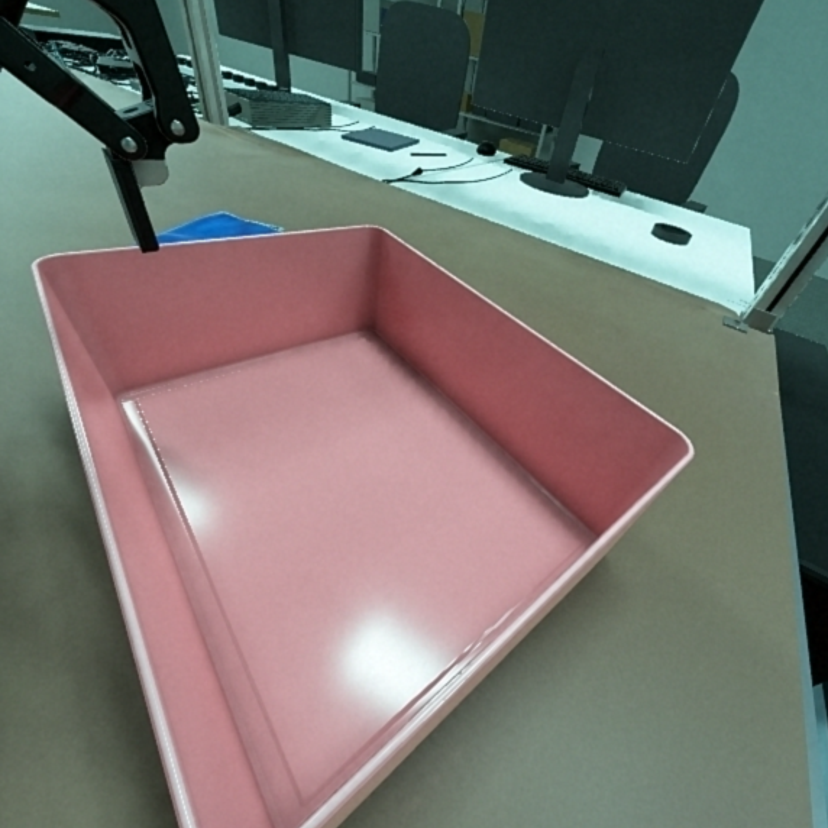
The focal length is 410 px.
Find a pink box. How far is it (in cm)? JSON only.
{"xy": [348, 589], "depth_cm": 22.9}
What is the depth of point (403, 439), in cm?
32.0
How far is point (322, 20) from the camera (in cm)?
121.0
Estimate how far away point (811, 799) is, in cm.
19.8
